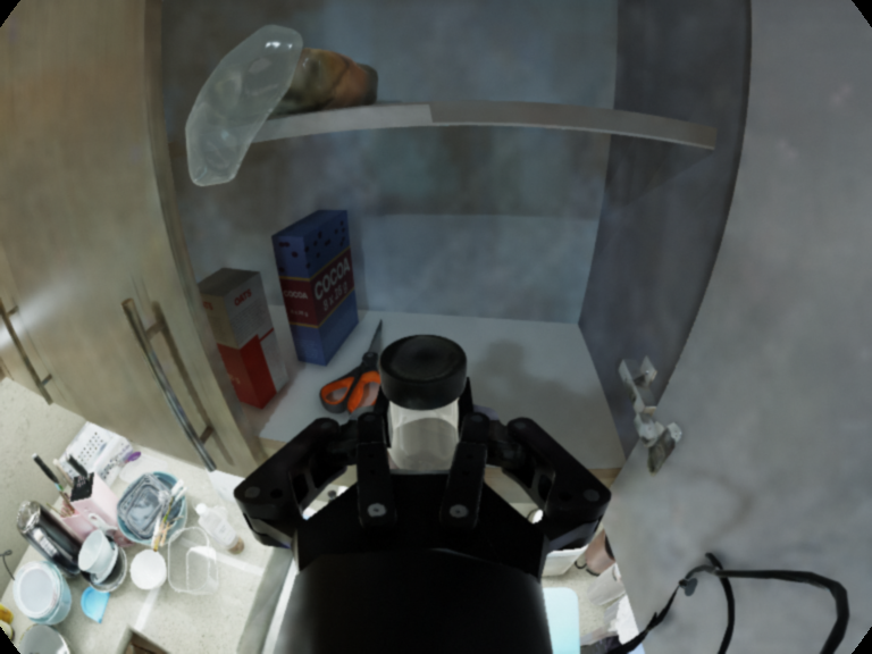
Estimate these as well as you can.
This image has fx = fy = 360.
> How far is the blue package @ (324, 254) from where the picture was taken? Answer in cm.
41.0 centimetres.
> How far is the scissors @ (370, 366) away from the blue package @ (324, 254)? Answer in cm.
14.5 centimetres.
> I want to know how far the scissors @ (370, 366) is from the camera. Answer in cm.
43.8 centimetres.
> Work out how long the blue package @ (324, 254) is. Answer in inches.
7.4 inches.
